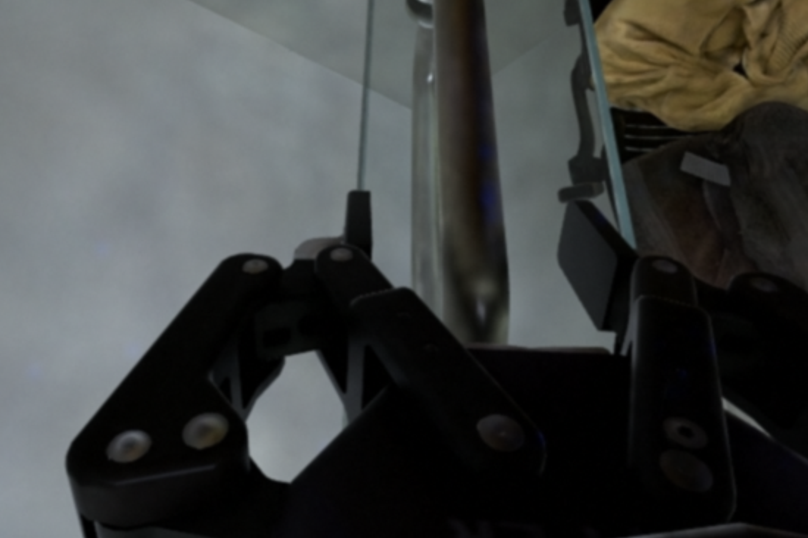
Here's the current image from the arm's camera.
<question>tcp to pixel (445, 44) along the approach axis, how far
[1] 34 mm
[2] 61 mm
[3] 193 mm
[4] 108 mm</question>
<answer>[1]</answer>
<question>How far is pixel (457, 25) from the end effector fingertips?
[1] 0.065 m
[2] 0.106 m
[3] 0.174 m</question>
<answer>[1]</answer>
